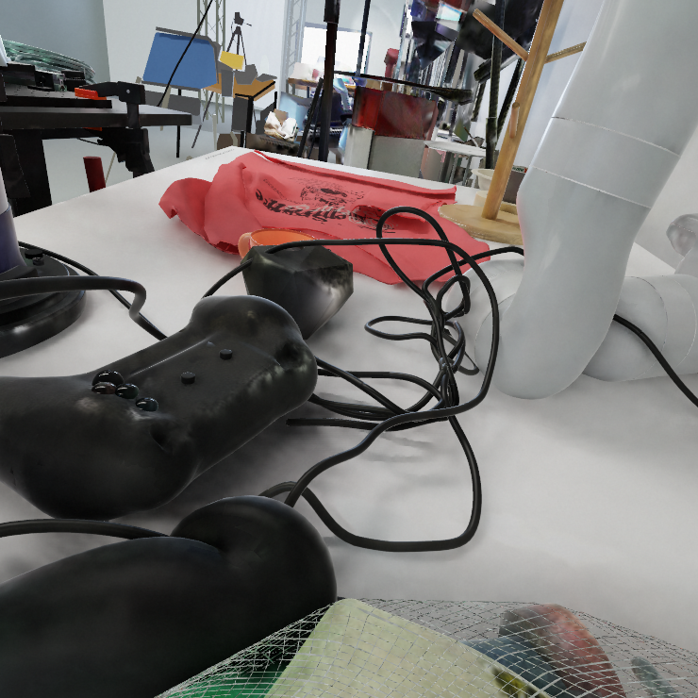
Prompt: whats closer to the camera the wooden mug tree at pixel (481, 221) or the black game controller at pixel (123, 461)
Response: The black game controller

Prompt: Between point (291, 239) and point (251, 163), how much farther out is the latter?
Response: ~40.3 cm

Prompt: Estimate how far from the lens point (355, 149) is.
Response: ~155.7 cm

